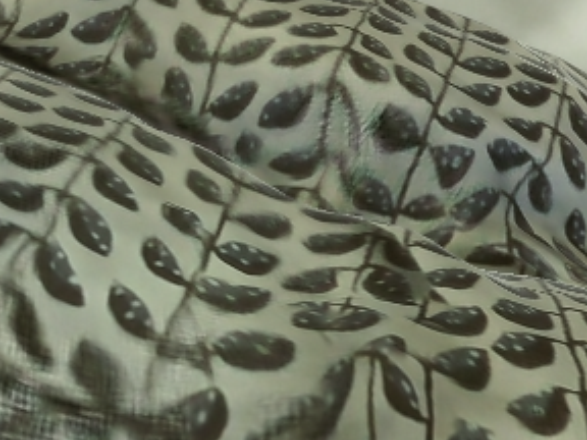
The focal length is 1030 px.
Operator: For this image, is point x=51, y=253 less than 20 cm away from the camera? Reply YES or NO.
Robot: NO
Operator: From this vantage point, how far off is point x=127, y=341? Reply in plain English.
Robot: The z-distance from the camera to point x=127, y=341 is 24.9 cm.
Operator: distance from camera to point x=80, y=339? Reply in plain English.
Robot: The picture puts point x=80, y=339 at a depth of 24.5 cm.
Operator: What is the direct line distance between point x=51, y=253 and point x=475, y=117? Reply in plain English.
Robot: A straight line from point x=51, y=253 to point x=475, y=117 would be 16.6 cm long.
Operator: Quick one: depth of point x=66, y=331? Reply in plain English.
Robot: The camera is separated from point x=66, y=331 by 24.5 cm.
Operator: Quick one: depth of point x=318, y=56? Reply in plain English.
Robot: The z-distance from the camera to point x=318, y=56 is 36.8 cm.
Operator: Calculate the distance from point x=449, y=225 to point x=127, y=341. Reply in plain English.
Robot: Taking depth into account, point x=449, y=225 and point x=127, y=341 are 14.3 cm apart.
